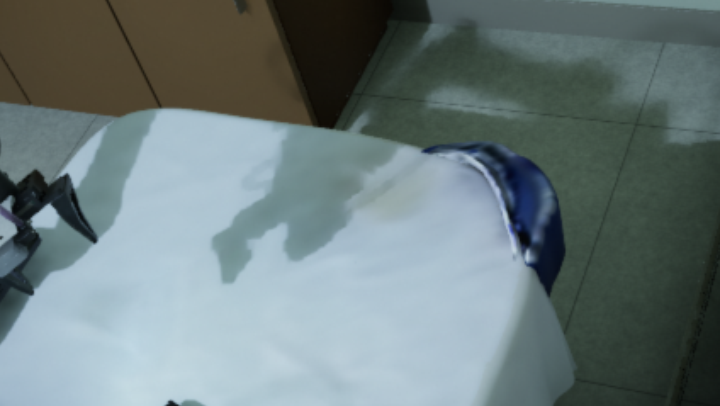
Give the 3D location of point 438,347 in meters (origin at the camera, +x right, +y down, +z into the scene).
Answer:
(0.097, 0.177, 1.491)

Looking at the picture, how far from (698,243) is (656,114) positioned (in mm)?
341

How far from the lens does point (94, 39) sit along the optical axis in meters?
2.51

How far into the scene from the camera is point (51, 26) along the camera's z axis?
2.53 metres

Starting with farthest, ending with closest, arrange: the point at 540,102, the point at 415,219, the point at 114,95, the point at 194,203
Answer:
the point at 114,95 → the point at 540,102 → the point at 194,203 → the point at 415,219

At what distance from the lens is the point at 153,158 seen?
185.2 centimetres

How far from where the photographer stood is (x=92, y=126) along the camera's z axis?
2769 millimetres

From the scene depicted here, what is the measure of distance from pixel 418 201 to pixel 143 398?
44.7 cm

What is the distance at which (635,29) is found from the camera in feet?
8.25

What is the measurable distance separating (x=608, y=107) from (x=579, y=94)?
0.07 meters

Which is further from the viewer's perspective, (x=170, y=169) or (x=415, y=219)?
(x=170, y=169)

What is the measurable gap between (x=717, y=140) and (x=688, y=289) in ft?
1.19

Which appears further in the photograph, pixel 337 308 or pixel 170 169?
pixel 170 169

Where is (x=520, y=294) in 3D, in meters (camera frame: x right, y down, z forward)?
(0.202, 0.115, 1.522)

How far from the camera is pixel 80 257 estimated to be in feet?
5.74

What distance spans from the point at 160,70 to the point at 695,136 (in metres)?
1.07

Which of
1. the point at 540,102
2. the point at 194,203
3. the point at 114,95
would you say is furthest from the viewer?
the point at 114,95

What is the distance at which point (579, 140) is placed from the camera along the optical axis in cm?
238.4

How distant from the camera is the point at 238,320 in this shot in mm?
1600

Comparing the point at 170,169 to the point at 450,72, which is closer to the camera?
the point at 170,169

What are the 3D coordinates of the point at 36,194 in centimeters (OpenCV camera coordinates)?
(-35.2, -0.9, 134.8)

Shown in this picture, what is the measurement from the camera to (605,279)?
7.031 ft

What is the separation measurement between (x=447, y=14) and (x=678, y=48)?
20.21 inches
